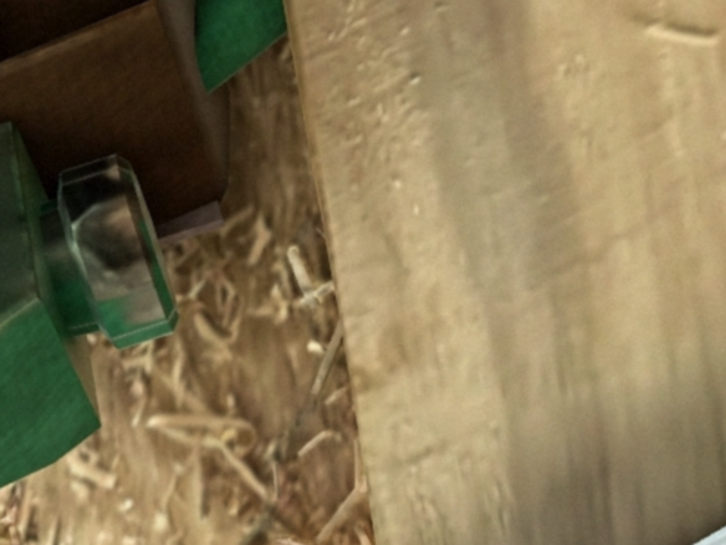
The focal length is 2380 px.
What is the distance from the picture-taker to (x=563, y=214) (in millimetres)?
561

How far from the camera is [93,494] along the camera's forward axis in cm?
71.7

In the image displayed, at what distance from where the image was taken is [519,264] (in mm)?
564

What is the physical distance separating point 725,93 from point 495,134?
0.063m

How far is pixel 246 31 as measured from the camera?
0.696 metres

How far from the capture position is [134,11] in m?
0.645

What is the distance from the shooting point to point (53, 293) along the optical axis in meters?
0.646

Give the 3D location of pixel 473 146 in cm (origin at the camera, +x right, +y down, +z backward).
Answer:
(2.7, -3.1, -58.6)

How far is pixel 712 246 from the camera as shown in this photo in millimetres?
533

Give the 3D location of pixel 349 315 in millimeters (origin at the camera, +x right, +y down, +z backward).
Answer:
(-3, 11, -589)

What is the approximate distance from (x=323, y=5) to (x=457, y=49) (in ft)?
0.165

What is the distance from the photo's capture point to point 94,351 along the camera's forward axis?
2.422 feet

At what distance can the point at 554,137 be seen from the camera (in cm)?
57.1

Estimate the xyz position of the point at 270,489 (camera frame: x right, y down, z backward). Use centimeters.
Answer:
(-2.6, 6.2, -67.6)

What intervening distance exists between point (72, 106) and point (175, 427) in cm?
10.4
